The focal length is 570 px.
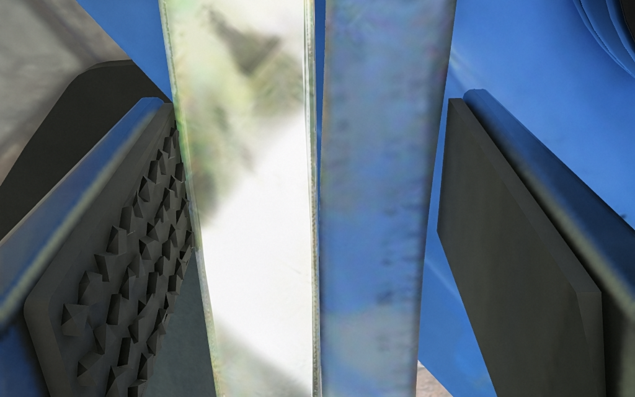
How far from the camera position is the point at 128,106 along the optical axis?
2.115 ft

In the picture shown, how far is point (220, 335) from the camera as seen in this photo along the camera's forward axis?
103 mm

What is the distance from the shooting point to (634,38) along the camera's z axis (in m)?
0.108

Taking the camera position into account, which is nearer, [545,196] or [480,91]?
[545,196]

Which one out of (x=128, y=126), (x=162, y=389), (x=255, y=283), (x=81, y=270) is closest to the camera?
(x=81, y=270)

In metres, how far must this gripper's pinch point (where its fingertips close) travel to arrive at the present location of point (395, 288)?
0.028

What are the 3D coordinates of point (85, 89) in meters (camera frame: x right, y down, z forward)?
(-0.260, -0.122, 0.635)

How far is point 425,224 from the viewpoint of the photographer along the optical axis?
9.8 centimetres

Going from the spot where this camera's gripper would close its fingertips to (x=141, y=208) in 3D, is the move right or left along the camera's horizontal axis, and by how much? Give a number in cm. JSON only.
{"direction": "left", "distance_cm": 2.1}

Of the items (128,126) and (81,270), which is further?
(128,126)

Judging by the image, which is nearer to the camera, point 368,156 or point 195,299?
point 368,156

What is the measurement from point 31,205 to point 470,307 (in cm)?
73.1

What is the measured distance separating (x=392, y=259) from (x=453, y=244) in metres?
0.017

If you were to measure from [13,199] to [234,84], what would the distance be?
717mm

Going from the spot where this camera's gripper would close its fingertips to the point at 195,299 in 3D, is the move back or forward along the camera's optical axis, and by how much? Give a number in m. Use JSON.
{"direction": "forward", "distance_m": 0.446}

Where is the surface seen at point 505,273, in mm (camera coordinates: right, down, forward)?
(21, 8, 62)

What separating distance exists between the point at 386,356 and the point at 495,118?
0.056m

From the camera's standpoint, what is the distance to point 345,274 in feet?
0.336

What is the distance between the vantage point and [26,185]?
691 millimetres

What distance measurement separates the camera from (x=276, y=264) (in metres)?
0.096

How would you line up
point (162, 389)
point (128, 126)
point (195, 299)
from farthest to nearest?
1. point (195, 299)
2. point (162, 389)
3. point (128, 126)

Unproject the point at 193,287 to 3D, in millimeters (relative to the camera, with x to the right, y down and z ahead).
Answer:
(-121, 86, 551)

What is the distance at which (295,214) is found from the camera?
0.299ft

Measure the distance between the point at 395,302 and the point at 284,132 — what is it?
0.133 feet

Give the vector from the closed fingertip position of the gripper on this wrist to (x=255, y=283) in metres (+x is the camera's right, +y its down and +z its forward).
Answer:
(-0.010, 0.019, 0.004)

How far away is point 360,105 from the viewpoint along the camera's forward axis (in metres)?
0.088
